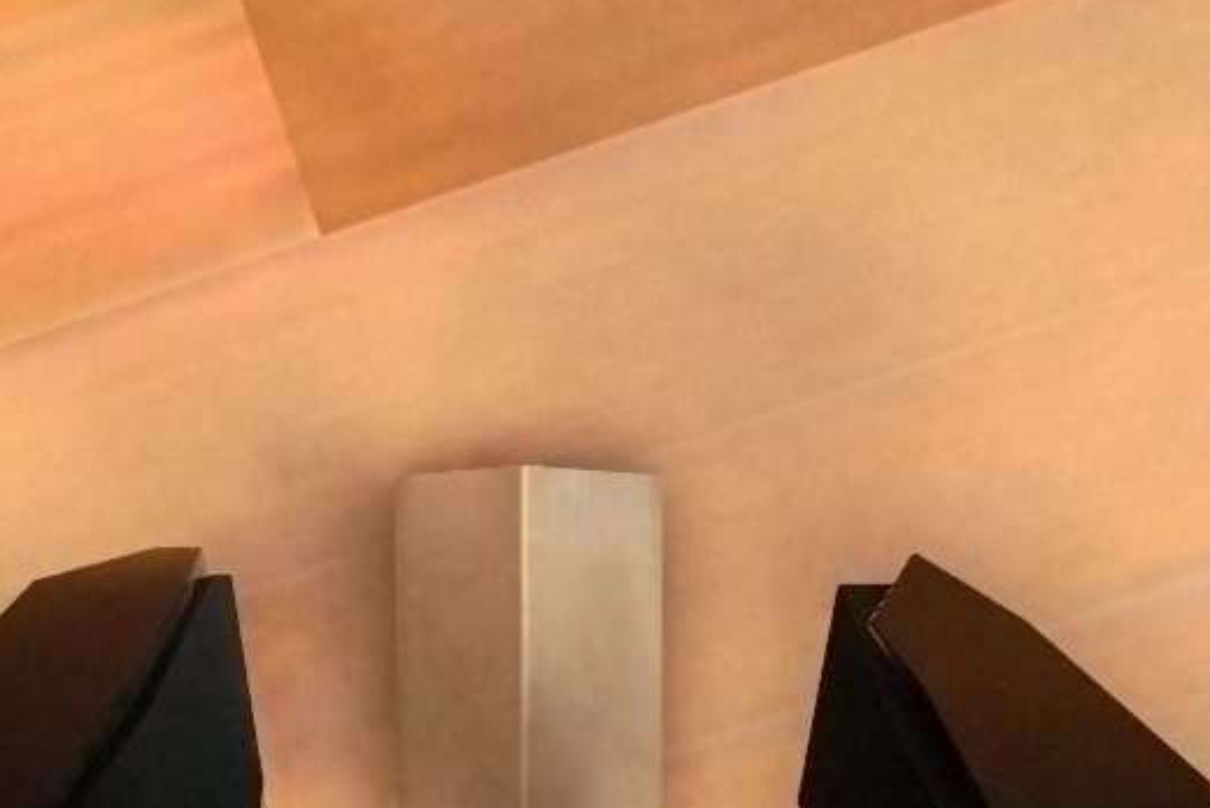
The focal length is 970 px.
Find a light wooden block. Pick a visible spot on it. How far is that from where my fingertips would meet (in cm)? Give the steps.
Where the fingertips would meet: at (531, 662), depth ≈ 7.6 cm
Light wooden block: at (575, 741), depth ≈ 8.2 cm
Forward = object depth - fingertip depth = 8.2 - 7.6 = 0.6 cm
Right of the fingertips ≈ 0.4 cm
Down from the fingertips ≈ 0.7 cm
Distance = sqrt(forward^2 + right^2 + down^2) = sqrt(0.6^2 + 0.4^2 + 0.7^2) = 1.0 cm
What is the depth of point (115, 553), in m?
0.097
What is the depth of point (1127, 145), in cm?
9.5
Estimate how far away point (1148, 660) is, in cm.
9.7
